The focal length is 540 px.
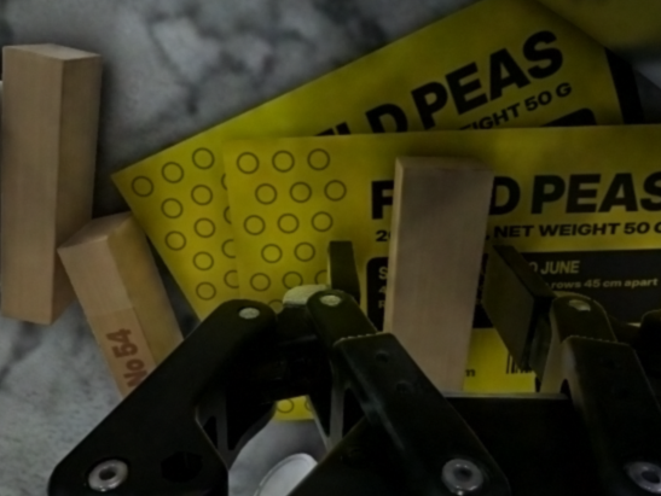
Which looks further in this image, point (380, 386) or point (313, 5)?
point (313, 5)

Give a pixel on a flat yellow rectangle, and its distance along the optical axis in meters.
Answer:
[566,71], 0.153 meters

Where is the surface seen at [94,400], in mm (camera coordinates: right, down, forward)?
(-86, 56, 196)

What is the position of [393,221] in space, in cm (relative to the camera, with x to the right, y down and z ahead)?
(1.9, -0.8, 16.1)

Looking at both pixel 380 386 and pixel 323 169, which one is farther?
pixel 323 169

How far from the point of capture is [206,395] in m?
0.092

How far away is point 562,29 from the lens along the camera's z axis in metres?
0.149

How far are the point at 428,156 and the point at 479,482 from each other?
0.107 meters

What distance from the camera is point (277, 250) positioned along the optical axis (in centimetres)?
17.0

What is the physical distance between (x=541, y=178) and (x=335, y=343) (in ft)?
0.309

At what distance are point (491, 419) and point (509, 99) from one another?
10.0cm

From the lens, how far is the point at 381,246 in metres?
0.170

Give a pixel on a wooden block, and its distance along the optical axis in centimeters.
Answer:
[429,297], 16.0 centimeters

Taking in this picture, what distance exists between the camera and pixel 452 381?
171 millimetres

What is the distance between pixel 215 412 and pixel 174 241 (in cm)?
8.4

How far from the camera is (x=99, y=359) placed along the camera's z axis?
0.623 feet

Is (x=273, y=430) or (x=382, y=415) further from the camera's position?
(x=273, y=430)

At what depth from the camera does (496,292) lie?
0.159m

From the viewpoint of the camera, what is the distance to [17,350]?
0.617ft
